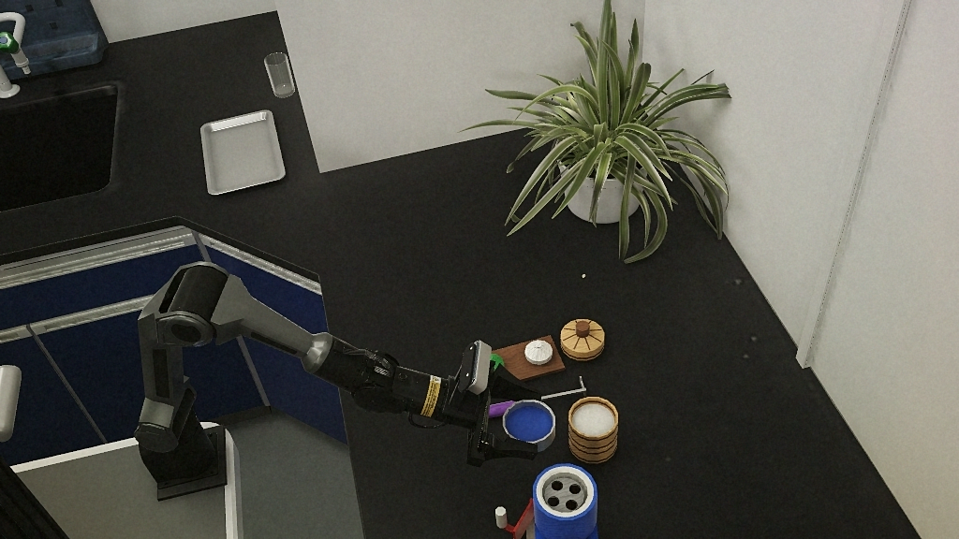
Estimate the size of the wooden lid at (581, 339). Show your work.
Actual span ≈ 7.0 cm
Edges: (561, 339), (604, 339)
Apparent span = 604 − 561 = 43 px
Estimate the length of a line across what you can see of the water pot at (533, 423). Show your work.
Actual span ≈ 7.5 cm
Edges: (504, 413), (555, 432)
Apparent span = √((555 − 504)² + (432 − 413)²) = 54 px
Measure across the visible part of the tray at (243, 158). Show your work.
Actual span ≈ 16.1 cm
Edges: (204, 160), (278, 143)
Apparent span = √((278 − 204)² + (160 − 143)²) = 76 px
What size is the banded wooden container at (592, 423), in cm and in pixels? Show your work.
Actual span ≈ 8.0 cm
Edges: (593, 396), (593, 450)
Apparent span = 450 − 396 = 54 px
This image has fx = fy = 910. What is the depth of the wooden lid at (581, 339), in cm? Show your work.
Distance = focal length × actual span / apparent span = 910 × 7.0 / 43 = 148.1 cm
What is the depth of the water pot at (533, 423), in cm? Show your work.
Distance = focal length × actual span / apparent span = 910 × 7.5 / 54 = 126.4 cm
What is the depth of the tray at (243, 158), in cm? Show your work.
Distance = focal length × actual span / apparent span = 910 × 16.1 / 76 = 192.8 cm
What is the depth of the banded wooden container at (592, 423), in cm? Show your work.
Distance = focal length × actual span / apparent span = 910 × 8.0 / 54 = 134.8 cm
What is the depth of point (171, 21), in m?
2.360
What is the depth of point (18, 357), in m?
2.039
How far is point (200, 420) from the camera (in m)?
2.343
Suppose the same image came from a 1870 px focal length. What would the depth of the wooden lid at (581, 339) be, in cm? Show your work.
Distance = focal length × actual span / apparent span = 1870 × 7.0 / 43 = 304.4 cm
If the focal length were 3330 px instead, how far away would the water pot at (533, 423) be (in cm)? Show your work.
Distance = focal length × actual span / apparent span = 3330 × 7.5 / 54 = 462.5 cm
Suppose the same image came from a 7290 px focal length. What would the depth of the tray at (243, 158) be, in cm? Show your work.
Distance = focal length × actual span / apparent span = 7290 × 16.1 / 76 = 1544.3 cm
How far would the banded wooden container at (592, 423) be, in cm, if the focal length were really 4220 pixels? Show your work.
Distance = focal length × actual span / apparent span = 4220 × 8.0 / 54 = 625.2 cm
